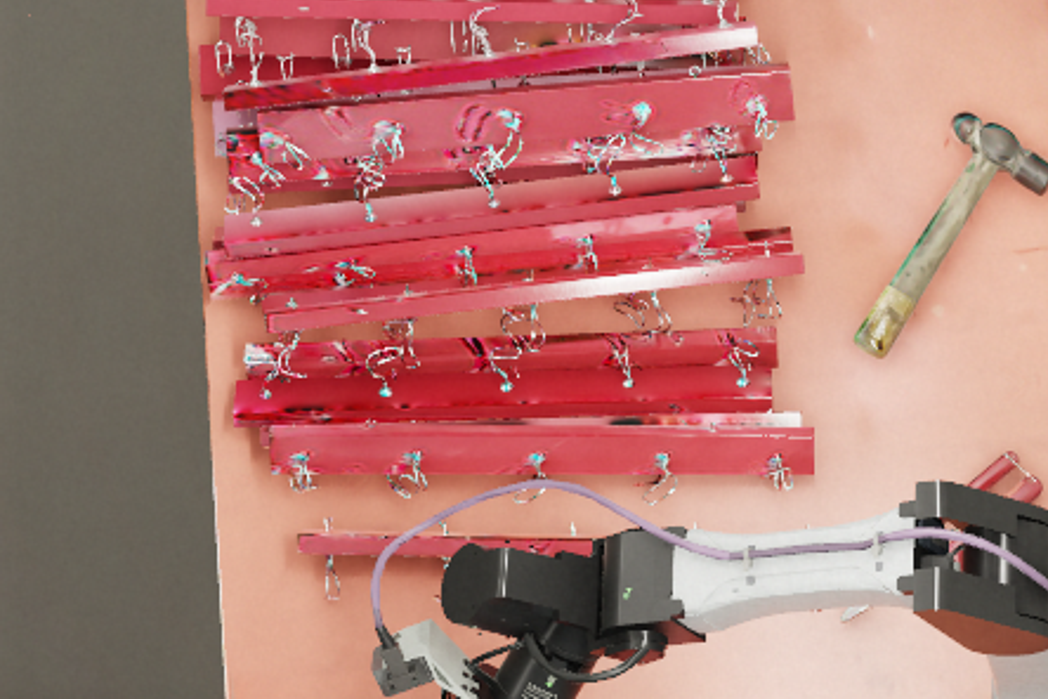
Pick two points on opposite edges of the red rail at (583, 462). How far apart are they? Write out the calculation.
Actual span ≈ 40.4 cm
Edge pixels: (271, 458), (813, 465)
Span in pixels = √((813 − 271)² + (465 − 458)²) = 542 px
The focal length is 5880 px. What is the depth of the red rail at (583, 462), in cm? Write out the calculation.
Distance from the camera = focal length × actual span / span in pixels = 5880 × 40.4 / 542 = 438.3 cm
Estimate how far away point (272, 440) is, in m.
4.377
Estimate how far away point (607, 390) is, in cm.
442.7
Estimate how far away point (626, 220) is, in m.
4.449
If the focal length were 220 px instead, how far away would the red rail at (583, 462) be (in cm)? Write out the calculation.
Distance from the camera = focal length × actual span / span in pixels = 220 × 40.4 / 542 = 16.4 cm
